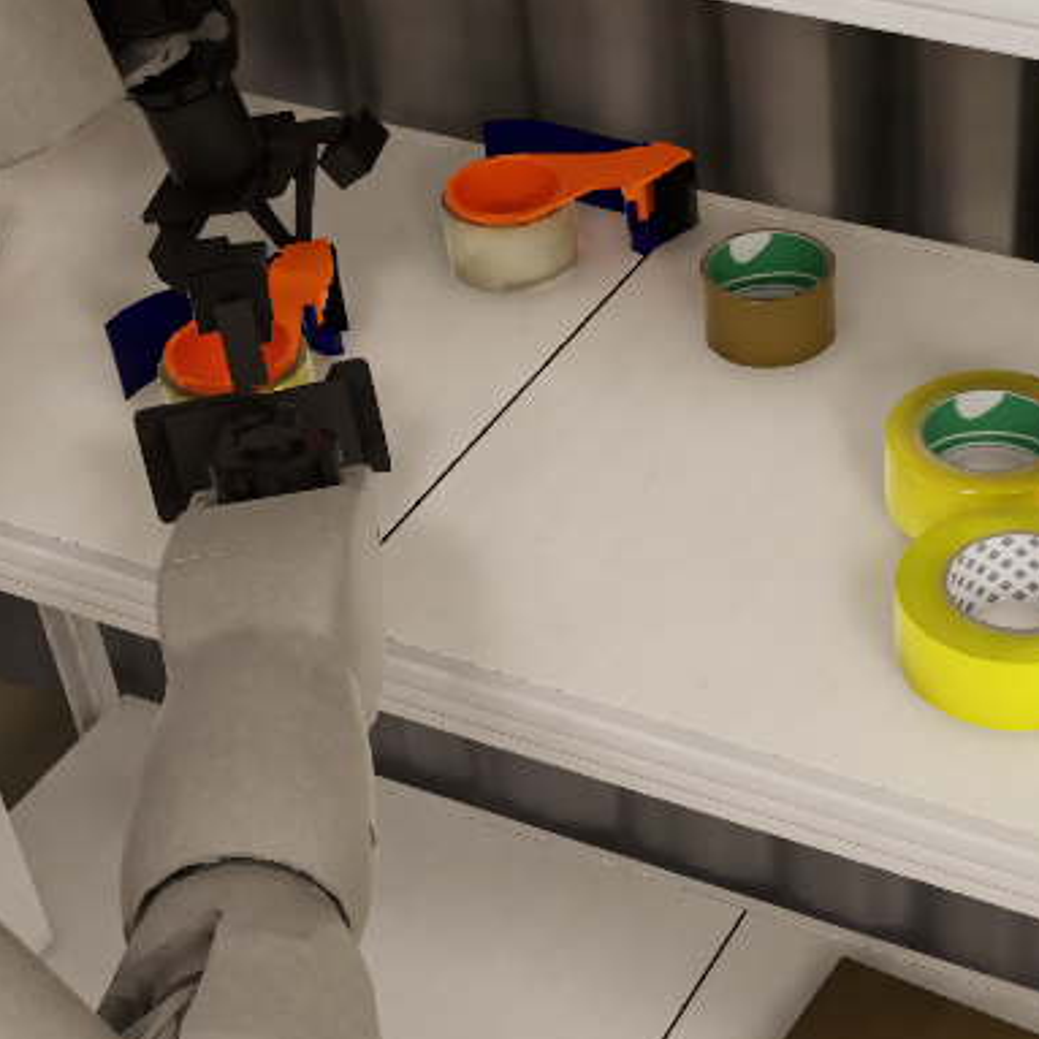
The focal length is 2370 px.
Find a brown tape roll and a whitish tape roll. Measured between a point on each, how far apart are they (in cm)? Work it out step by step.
Brown tape roll: at (766, 313), depth ≈ 145.8 cm
Whitish tape roll: at (484, 261), depth ≈ 154.7 cm
Difference across the image ≈ 19.0 cm
Depth difference = 154.7 − 145.8 = 8.9 cm
Straight-line distance = √(difference across the image² + depth difference²) = √(19.0² + 8.9²) = 21.0 cm
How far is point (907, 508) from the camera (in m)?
1.344
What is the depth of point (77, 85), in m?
1.306
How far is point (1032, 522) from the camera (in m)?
1.286
